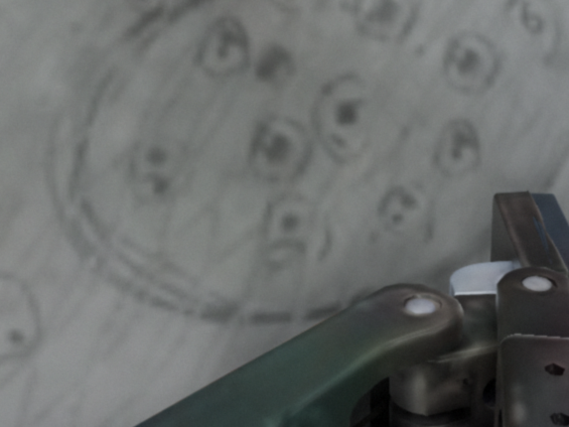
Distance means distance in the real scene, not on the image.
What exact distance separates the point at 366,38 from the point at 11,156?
0.251 ft

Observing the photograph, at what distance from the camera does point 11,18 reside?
176mm

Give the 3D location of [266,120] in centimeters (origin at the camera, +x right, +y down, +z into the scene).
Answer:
(-0.4, -1.9, 18.2)

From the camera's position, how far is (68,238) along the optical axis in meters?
0.172

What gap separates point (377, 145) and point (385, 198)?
1.1 centimetres

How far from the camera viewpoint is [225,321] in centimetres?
17.5

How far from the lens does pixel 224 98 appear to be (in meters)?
0.181

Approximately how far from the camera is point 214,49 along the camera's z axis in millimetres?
182

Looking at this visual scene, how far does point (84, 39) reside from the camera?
0.585ft

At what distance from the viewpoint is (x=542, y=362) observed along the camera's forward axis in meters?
0.097

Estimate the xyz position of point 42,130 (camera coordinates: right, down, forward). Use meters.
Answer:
(-0.047, -0.016, 0.175)

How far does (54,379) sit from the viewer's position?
0.168 m

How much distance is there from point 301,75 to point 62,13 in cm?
4.9

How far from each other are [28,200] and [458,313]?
3.65 inches

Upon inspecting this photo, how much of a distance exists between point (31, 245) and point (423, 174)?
81 mm

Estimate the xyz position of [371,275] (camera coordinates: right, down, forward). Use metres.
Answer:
(0.018, 0.013, 0.180)

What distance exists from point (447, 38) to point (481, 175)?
3.1 centimetres

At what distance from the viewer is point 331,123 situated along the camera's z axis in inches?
7.23
